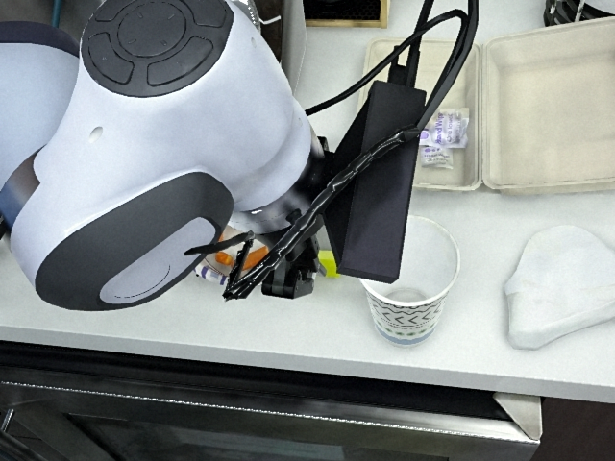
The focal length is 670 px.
Operator: depth of point (89, 373)
Use a full sentence.
Robot: Measured from the camera, point (89, 373) is 70.4 cm away.
Operator: Determine whether the small white packet located at (438, 158) is positioned farther from the camera than point (500, 361). Reply YES or NO.
Robot: YES
Operator: Need depth of point (355, 417) from the camera. Use a full sentence.
Robot: The z-distance from the camera to point (355, 417) is 66.1 cm.
